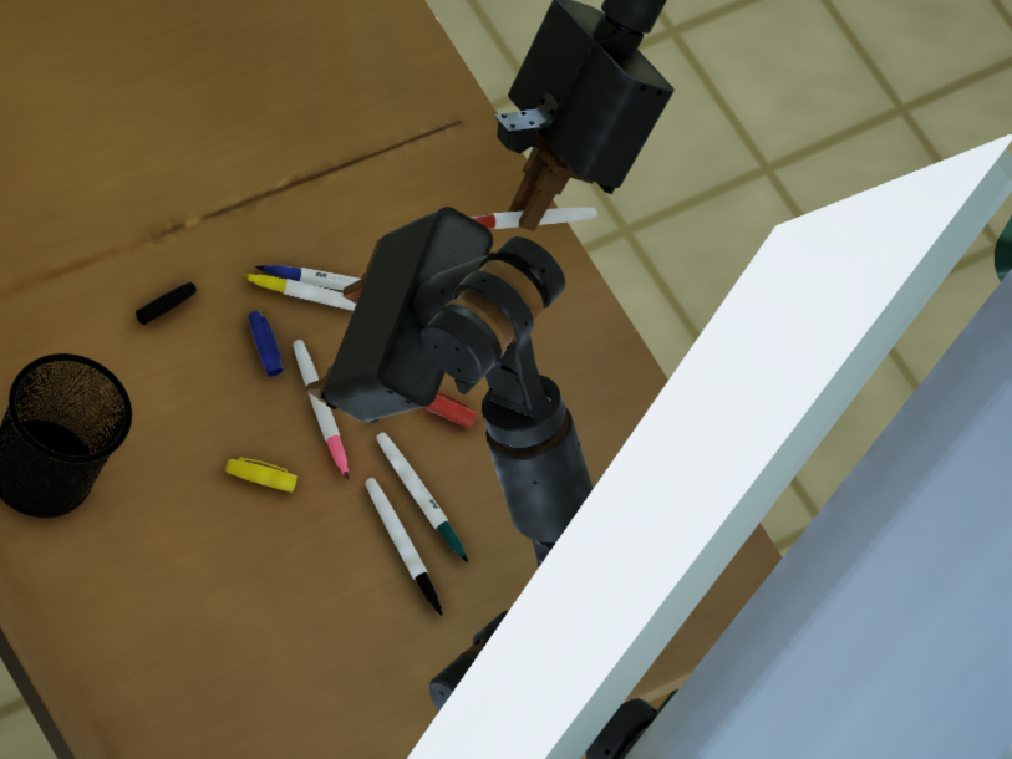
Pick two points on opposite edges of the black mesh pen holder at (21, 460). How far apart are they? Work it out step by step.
Actual span ~ 8.6 cm
Edge pixels: (8, 404), (103, 466)
Span in the image = sqrt((103 - 8)**2 + (466 - 404)**2) = 113 px
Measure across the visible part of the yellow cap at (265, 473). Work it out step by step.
Actual span ~ 5.4 cm
Edge pixels: (228, 462), (296, 483)
Span in the image = sqrt((296 - 228)**2 + (483 - 462)**2) = 71 px
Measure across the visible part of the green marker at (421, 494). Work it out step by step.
Actual span ~ 12.2 cm
Edge pixels: (379, 433), (467, 562)
Span in the image = sqrt((467 - 379)**2 + (562 - 433)**2) = 156 px
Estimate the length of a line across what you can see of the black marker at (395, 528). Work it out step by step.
Actual span ~ 12.2 cm
Edge pixels: (369, 479), (441, 615)
Span in the image = sqrt((441 - 369)**2 + (615 - 479)**2) = 154 px
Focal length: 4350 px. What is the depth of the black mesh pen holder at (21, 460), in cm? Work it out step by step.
Distance = focal length * actual span / span in the image = 4350 * 8.6 / 113 = 331.1 cm
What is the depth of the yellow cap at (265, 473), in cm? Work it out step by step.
Distance = focal length * actual span / span in the image = 4350 * 5.4 / 71 = 330.8 cm
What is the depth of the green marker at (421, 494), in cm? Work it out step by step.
Distance = focal length * actual span / span in the image = 4350 * 12.2 / 156 = 340.2 cm
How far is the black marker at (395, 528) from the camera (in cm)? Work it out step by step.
Distance = focal length * actual span / span in the image = 4350 * 12.2 / 154 = 344.6 cm
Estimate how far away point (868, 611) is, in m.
2.222
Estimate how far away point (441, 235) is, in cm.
306.0
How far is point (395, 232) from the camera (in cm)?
311.8
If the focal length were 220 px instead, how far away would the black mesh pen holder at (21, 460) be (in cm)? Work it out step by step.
Distance = focal length * actual span / span in the image = 220 * 8.6 / 113 = 16.7 cm
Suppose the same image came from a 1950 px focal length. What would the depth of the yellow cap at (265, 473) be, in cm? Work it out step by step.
Distance = focal length * actual span / span in the image = 1950 * 5.4 / 71 = 148.3 cm
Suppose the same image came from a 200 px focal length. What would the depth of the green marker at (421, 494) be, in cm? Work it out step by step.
Distance = focal length * actual span / span in the image = 200 * 12.2 / 156 = 15.6 cm
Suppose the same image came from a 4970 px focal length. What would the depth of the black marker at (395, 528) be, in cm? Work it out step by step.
Distance = focal length * actual span / span in the image = 4970 * 12.2 / 154 = 393.7 cm
